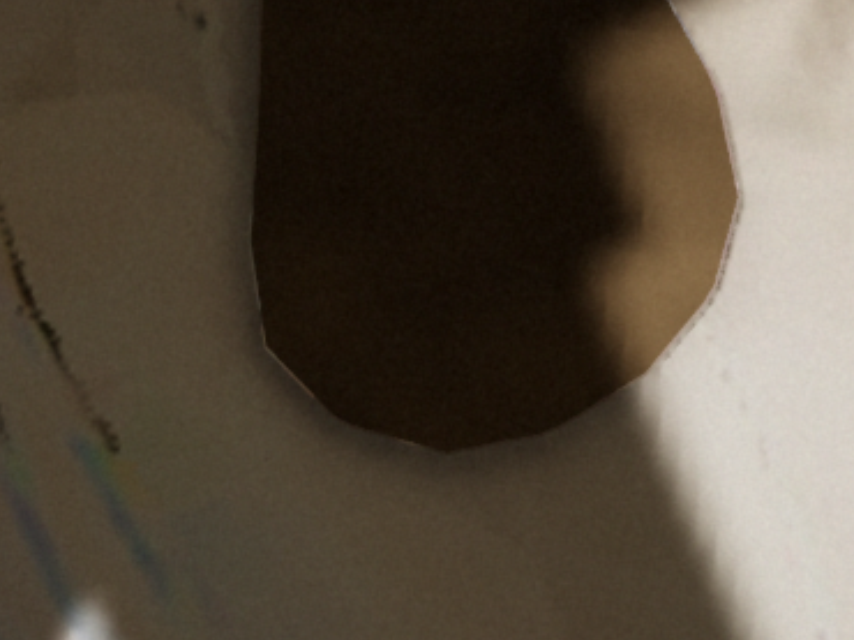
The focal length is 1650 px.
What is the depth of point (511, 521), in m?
0.194
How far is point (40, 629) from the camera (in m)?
0.200
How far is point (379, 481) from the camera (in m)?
0.197
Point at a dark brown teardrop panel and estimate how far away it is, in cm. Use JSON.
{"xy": [418, 139], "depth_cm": 19.8}
